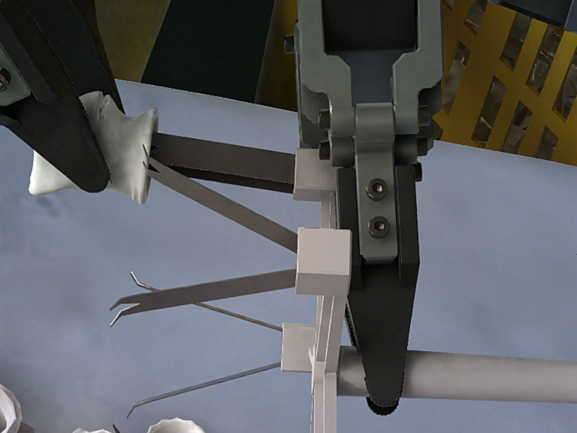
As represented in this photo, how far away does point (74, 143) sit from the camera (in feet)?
1.905

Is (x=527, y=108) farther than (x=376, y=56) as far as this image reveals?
Yes

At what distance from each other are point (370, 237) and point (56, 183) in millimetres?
81

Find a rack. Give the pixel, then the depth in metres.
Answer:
(330,286), 0.557 metres

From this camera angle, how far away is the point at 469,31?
1.154m

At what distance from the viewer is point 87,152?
58.2 centimetres

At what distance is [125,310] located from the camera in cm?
55.2

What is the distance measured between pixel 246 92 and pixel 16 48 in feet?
3.026

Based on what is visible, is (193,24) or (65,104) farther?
(193,24)

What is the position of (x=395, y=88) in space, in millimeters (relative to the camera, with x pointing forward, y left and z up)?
(593, -27, 33)

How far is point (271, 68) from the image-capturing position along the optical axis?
1324 millimetres

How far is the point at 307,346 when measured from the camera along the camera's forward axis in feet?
2.133

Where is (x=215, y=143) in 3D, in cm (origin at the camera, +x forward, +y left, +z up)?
(60.5, 1.9, 1.9)

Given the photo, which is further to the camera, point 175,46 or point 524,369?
point 175,46

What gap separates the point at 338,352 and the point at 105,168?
0.247 ft

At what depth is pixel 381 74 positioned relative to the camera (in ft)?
2.037

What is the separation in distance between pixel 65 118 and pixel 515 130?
644 mm

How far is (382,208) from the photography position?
1.957 ft
